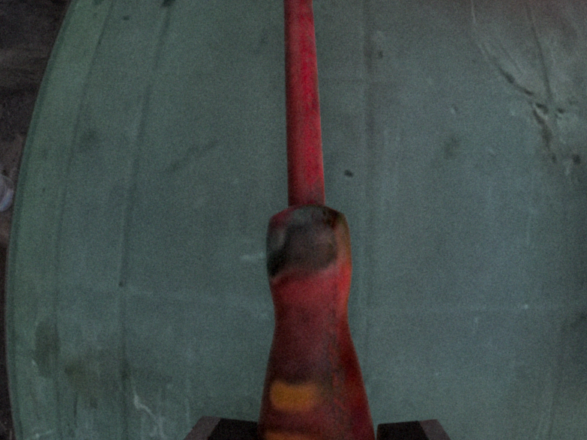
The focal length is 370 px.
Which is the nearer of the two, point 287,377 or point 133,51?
point 287,377

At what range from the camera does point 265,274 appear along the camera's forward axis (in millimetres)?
142

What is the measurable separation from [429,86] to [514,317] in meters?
0.111

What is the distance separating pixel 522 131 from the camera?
5.87 inches

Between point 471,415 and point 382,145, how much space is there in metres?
0.125

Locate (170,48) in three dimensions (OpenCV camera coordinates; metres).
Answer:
(-0.060, -0.083, 0.158)

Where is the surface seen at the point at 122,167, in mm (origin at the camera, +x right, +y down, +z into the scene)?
(-76, -23, 149)

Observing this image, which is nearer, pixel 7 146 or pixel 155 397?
pixel 155 397

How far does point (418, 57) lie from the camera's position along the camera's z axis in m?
0.155

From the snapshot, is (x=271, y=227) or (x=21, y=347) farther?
(x=21, y=347)

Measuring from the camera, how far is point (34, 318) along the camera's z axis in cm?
14.0

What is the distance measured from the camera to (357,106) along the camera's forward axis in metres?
0.151

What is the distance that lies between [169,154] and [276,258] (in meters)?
0.096

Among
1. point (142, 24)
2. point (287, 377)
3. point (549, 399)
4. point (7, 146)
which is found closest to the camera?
point (287, 377)

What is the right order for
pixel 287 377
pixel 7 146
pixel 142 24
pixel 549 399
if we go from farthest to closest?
pixel 7 146, pixel 142 24, pixel 549 399, pixel 287 377

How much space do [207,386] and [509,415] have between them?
135 mm

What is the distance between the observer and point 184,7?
16.1 cm

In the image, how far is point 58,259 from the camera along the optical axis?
14.4cm

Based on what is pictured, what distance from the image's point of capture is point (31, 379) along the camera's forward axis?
0.135 metres

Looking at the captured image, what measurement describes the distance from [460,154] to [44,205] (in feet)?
0.636

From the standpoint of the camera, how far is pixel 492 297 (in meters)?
0.139

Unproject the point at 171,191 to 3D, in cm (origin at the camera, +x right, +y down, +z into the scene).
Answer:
(-5.1, -1.2, 14.7)

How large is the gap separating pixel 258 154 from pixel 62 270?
10.4cm
